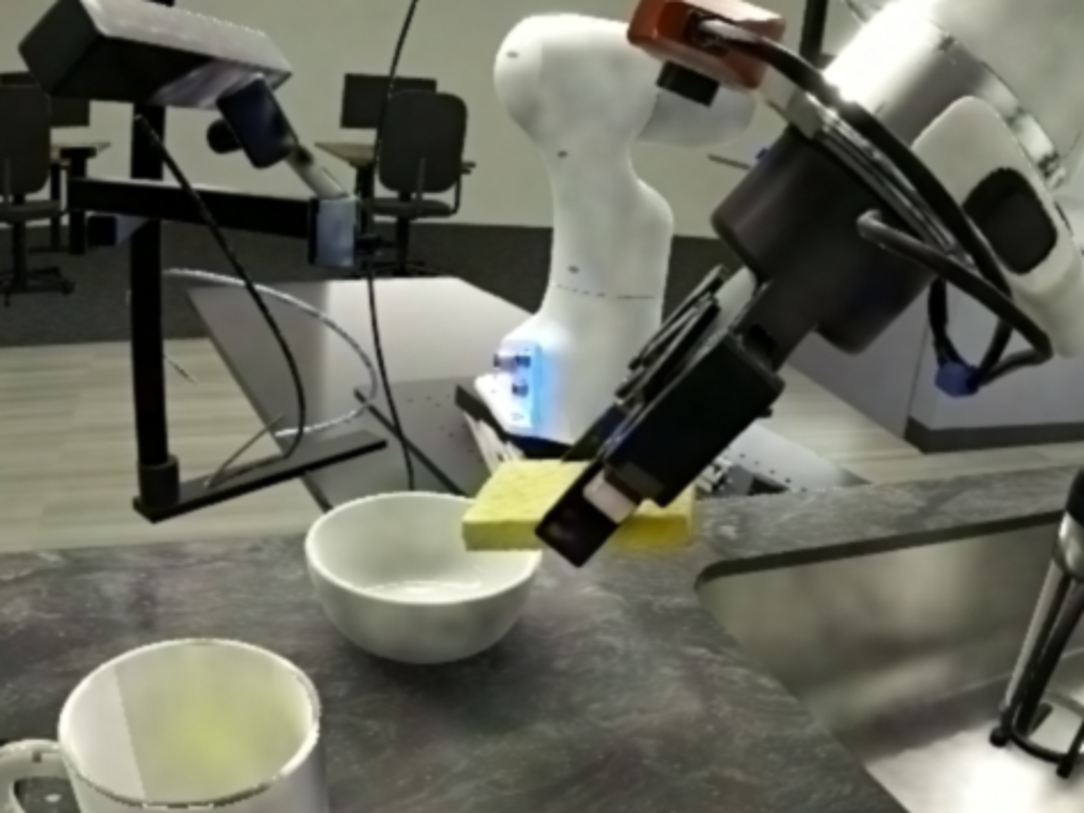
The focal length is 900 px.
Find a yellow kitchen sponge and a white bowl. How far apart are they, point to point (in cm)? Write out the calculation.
Yellow kitchen sponge: at (529, 501), depth ~ 33.7 cm
White bowl: at (451, 609), depth ~ 38.6 cm
Offset across the image ~ 6.5 cm
Depth offset = 38.6 - 33.7 = 4.9 cm
Distance = sqrt(offset across the image**2 + depth offset**2) = sqrt(6.5**2 + 4.9**2) = 8.1 cm
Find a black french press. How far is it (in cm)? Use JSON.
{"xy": [1059, 676], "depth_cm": 60.7}
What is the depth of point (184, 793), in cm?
28.1
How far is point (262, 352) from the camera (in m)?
1.189
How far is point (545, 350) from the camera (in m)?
0.823
